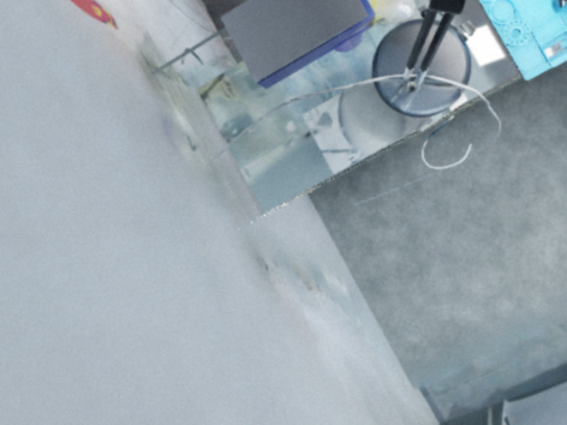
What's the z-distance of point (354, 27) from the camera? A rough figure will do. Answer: 83cm
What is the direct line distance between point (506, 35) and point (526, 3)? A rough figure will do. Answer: 6cm
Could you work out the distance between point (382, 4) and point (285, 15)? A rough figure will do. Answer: 17cm
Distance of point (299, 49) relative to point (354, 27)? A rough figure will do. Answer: 9cm
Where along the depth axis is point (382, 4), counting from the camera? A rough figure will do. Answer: 88cm
